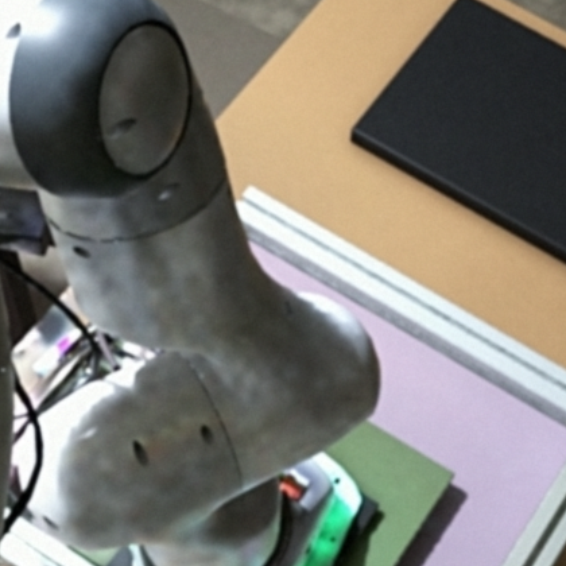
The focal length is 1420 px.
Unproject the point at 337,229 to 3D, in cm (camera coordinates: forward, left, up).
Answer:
(149.8, -5.8, 5.5)

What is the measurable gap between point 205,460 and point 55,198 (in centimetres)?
20.6

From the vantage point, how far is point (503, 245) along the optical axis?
149.5 cm

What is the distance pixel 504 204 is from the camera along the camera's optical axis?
1.492 meters

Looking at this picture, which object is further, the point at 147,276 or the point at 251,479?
the point at 251,479

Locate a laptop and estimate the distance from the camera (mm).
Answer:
(518, 156), 1524 mm

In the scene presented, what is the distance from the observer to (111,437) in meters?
0.899

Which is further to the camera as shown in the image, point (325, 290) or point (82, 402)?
point (325, 290)

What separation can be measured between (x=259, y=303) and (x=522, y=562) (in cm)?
52.2

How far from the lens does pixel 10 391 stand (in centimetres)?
71.0

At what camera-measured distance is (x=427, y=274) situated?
147.4cm

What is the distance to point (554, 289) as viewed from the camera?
1.470 metres

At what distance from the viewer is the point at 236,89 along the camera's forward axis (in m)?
2.546

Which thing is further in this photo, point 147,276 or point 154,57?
point 147,276

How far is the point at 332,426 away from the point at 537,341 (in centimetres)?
54.1

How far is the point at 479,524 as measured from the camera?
1329mm

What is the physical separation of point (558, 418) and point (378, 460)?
7.66 inches

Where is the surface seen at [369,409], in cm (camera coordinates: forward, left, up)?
(96.6, -5.9, -8.6)
